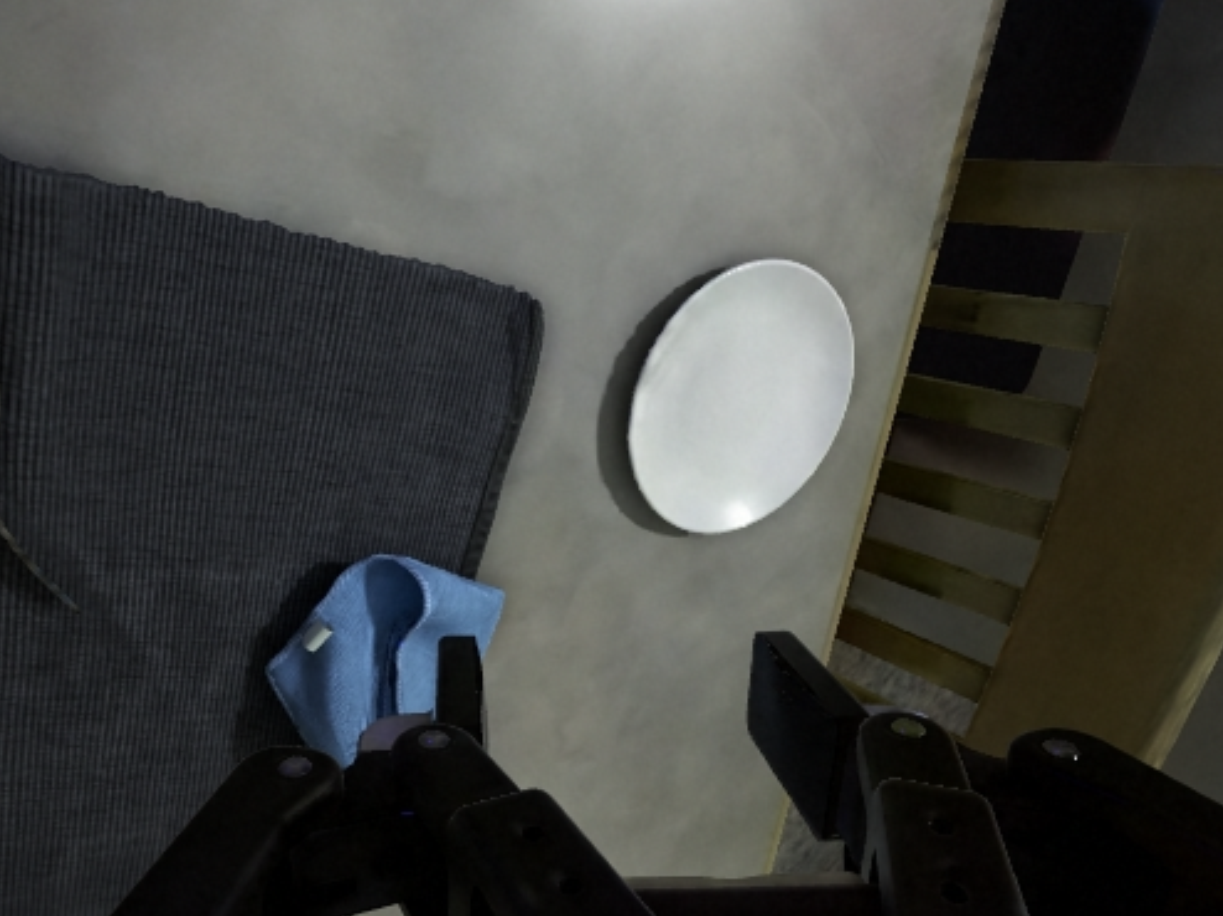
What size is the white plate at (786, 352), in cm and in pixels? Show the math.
Physical span ≈ 13.9 cm
Edges: (676, 525), (806, 265)
Span in pixels = sqrt((806 - 676)^2 + (525 - 265)^2) = 291 px
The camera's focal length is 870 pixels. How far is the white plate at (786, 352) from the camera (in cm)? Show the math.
Distance from the camera = focal length * physical span / span in pixels = 870 * 13.9 / 291 = 41.6 cm
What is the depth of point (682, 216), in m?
0.388
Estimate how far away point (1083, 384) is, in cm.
119.1
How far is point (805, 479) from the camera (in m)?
0.472
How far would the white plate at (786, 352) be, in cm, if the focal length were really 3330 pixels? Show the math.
Distance from the camera = focal length * physical span / span in pixels = 3330 * 13.9 / 291 = 159.1 cm
